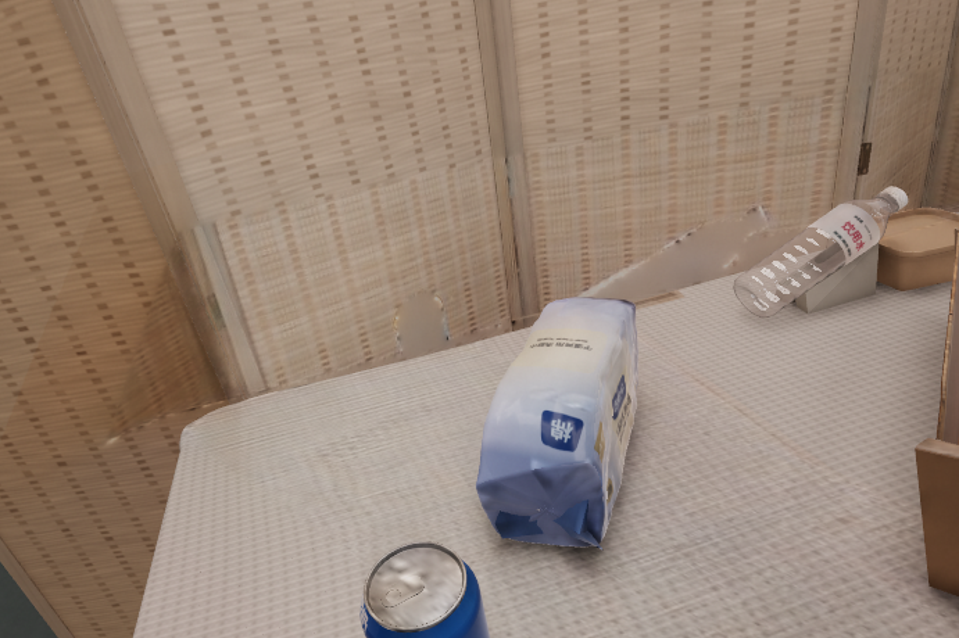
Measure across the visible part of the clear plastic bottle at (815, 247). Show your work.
Actual size ≈ 5.6 cm
Edges: (803, 231), (833, 273)
Size in pixels = sqrt((833 - 803)^2 + (273 - 231)^2) = 52 px
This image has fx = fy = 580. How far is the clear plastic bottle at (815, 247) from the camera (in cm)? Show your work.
Distance from the camera = focal length * actual size / size in pixels = 580 * 5.6 / 52 = 62.5 cm
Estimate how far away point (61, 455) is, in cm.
85.4
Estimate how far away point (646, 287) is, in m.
1.047
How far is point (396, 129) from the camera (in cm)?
83.9
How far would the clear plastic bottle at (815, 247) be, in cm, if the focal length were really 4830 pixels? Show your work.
Distance from the camera = focal length * actual size / size in pixels = 4830 * 5.6 / 52 = 520.2 cm
